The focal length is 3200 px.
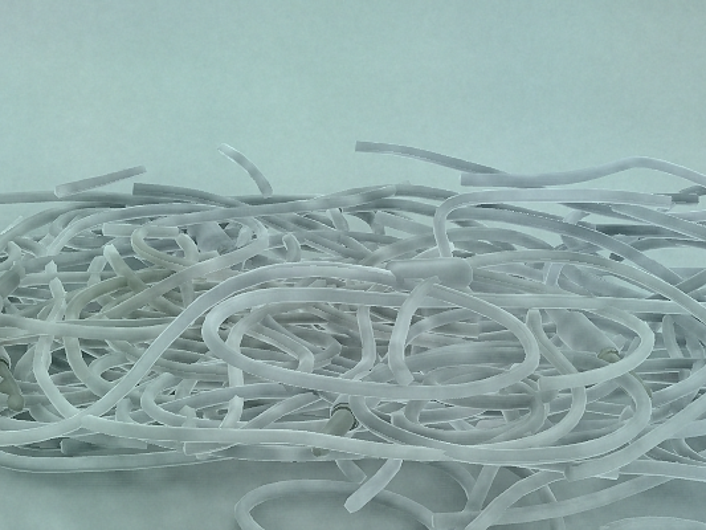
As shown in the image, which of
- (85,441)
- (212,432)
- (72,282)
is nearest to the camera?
(212,432)

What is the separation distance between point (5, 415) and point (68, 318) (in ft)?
0.065

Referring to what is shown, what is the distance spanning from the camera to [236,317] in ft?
1.794

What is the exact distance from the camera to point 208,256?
575mm

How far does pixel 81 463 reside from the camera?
52.3 centimetres

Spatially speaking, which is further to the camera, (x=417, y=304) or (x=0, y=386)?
(x=0, y=386)

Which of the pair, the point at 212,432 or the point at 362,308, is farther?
the point at 362,308

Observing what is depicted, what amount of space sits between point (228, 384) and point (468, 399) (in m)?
0.052

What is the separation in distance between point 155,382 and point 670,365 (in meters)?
0.089

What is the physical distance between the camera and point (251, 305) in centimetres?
48.9

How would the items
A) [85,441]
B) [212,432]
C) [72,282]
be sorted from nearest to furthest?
[212,432], [85,441], [72,282]

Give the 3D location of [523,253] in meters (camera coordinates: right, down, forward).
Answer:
(0.028, -0.002, 0.515)

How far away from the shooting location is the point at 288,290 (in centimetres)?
49.2

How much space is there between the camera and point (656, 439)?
50.8cm

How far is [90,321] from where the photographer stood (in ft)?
1.763

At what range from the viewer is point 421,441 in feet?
1.578

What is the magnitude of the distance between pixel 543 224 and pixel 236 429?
118mm

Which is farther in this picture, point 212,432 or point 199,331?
point 199,331

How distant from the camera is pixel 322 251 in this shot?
58.7 centimetres

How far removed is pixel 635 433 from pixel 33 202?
14.5cm

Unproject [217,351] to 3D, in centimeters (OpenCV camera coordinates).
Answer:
(-2.0, 1.3, 47.3)

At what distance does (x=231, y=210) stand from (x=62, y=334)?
0.060 metres

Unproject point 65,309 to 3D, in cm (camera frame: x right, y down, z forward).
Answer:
(-5.0, 0.8, 55.3)
